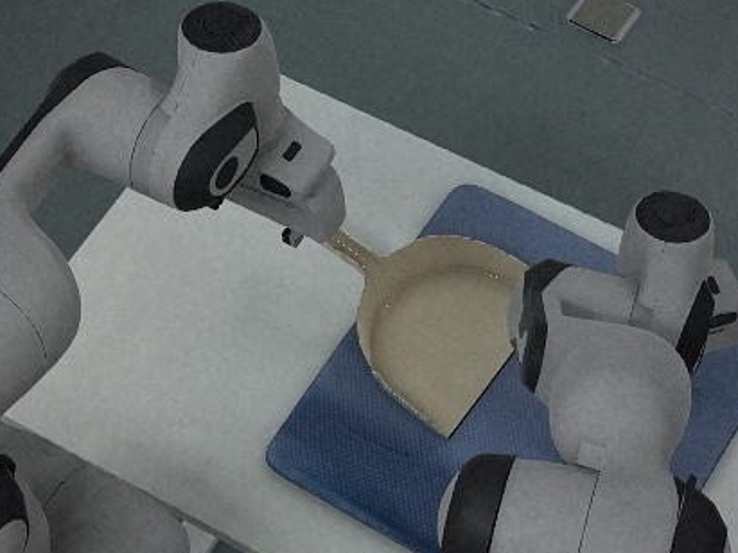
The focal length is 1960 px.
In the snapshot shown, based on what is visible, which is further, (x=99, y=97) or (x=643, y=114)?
(x=643, y=114)

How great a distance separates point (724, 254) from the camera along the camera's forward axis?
3132 millimetres

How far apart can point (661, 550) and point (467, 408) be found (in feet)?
2.44

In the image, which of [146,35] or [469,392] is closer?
[469,392]

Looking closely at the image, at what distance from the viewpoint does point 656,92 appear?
10.860 ft

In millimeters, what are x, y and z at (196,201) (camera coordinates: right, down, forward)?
(-148, -64, 1687)

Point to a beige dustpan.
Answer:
(453, 343)

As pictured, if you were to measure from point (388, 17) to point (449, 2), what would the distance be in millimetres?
111

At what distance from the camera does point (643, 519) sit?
4.663 ft

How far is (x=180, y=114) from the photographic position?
1.67m

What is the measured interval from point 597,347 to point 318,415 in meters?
0.67

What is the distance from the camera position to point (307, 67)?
3.35m

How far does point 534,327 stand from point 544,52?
5.796 feet

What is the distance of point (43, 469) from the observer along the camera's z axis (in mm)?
1799

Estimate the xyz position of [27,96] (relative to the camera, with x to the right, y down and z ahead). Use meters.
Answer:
(-0.580, -0.307, 3.334)

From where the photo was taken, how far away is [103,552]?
176.6 cm

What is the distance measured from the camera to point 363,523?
6.843ft

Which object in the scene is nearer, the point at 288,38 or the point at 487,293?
the point at 487,293
